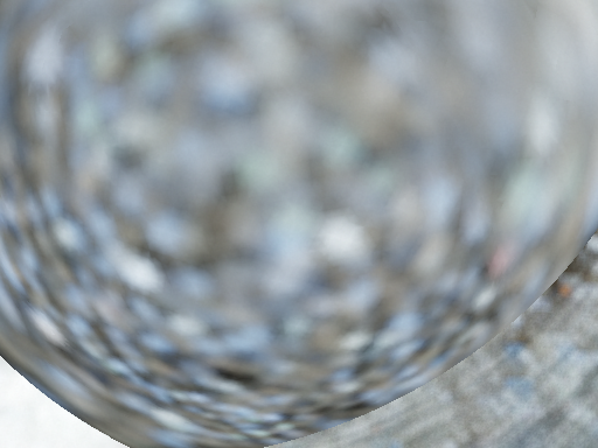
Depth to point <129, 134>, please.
The camera is 20.7 inches from point <129, 134>.

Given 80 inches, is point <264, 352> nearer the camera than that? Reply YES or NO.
YES

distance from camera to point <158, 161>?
Estimated at 22.2 inches.

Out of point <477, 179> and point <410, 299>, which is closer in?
Point <477, 179> is closer.

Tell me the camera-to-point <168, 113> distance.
It's 20.5 inches away.

